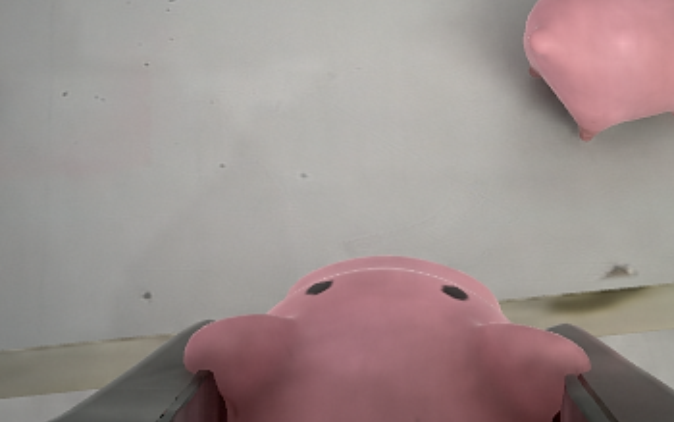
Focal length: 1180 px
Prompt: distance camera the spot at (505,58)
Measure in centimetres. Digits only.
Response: 23.0

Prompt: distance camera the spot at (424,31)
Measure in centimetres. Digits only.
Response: 23.4

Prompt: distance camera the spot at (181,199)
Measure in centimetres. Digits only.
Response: 20.9

